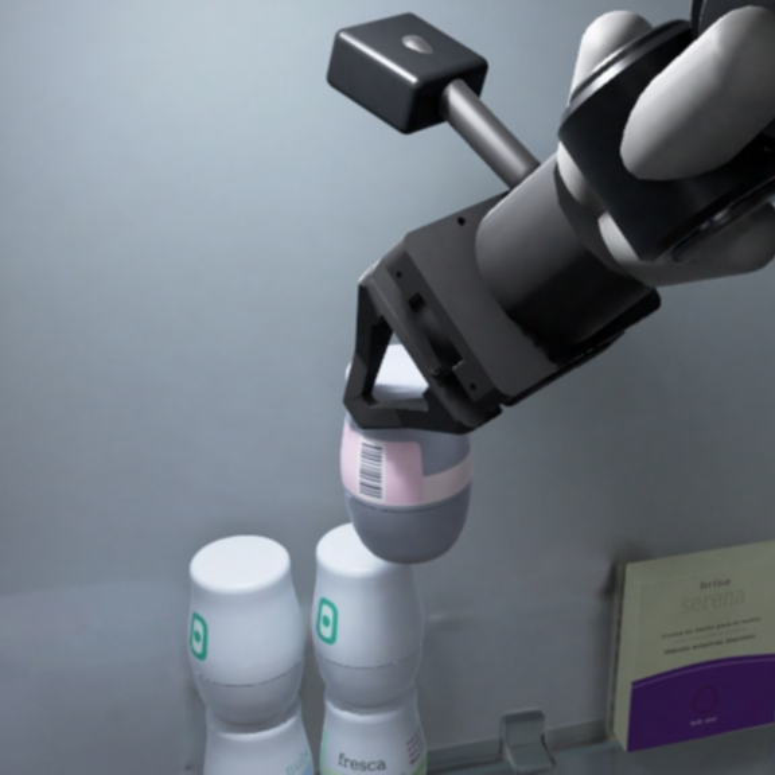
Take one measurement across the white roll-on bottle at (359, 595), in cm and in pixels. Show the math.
Real size ≈ 5.0 cm
Edge pixels: (313, 595), (419, 595)
Apparent size = 419 − 313 = 106 px
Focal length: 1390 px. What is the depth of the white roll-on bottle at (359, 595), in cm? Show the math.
Depth = focal length × real size ÷ apparent size = 1390 × 5.0 ÷ 106 = 65.6 cm
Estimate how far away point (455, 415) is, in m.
0.483
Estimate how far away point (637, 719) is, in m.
0.770
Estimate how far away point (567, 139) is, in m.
0.403
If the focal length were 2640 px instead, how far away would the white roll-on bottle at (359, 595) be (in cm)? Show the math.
Depth = focal length × real size ÷ apparent size = 2640 × 5.0 ÷ 106 = 124.5 cm
